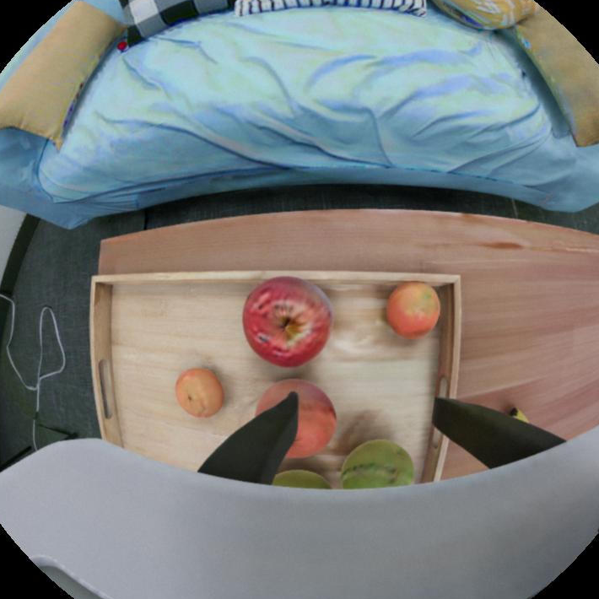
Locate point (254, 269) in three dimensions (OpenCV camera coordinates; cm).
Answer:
(-4.8, -3.2, 27.0)

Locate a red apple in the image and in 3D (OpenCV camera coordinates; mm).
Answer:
[278, 310], at (-15, 8, 188)

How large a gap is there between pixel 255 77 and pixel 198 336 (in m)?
0.400

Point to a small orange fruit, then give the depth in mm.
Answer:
[196,384], 225 mm

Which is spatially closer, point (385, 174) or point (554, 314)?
point (554, 314)

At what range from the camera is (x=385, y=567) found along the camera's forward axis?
22 millimetres

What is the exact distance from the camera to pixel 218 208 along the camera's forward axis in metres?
0.785

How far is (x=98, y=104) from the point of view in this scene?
0.335m

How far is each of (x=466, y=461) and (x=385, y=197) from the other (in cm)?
73.7

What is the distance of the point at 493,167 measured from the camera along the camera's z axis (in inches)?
16.74

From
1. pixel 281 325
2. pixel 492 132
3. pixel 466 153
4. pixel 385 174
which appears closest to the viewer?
pixel 281 325

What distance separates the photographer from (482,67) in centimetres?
27.8

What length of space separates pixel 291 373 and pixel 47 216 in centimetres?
84.5

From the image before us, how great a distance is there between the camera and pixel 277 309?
188mm

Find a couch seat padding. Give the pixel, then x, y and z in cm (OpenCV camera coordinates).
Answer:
(349, 58), at (8.2, -39.9, 29.4)

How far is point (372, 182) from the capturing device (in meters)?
0.555

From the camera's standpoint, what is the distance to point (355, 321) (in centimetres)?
25.7

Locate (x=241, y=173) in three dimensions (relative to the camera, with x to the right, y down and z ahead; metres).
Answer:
(-0.125, -0.271, 0.505)

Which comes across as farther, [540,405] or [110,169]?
[110,169]

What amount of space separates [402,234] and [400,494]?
26.3 centimetres
